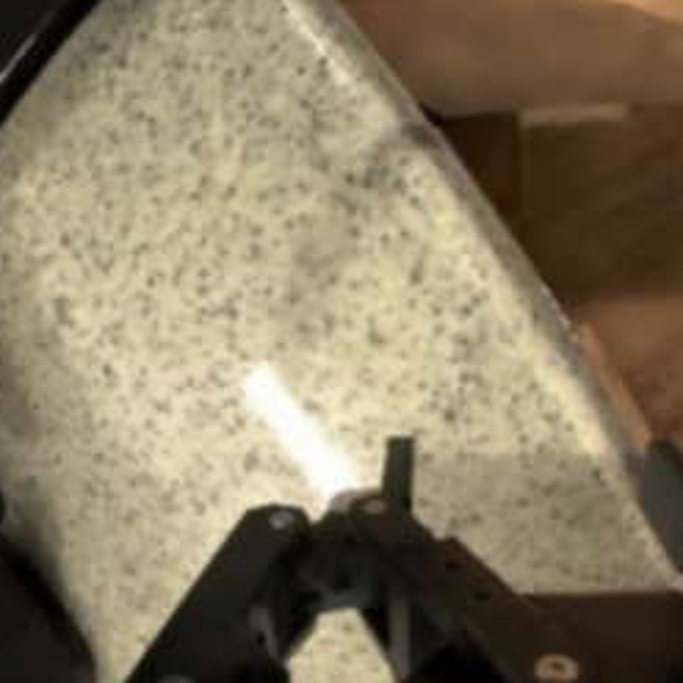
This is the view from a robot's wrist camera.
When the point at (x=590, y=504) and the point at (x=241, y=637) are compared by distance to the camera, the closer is the point at (x=241, y=637).
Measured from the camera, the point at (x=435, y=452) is 22 centimetres away.
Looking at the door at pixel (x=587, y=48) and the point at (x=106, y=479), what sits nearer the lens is the point at (x=106, y=479).
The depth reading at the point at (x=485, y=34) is 38 centimetres.
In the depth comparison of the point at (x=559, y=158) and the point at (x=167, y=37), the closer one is the point at (x=167, y=37).
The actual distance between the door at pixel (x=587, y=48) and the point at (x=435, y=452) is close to 38 centimetres.
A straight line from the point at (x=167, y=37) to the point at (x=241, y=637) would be 21 centimetres long.
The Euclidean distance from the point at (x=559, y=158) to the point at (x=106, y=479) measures 90 centimetres.
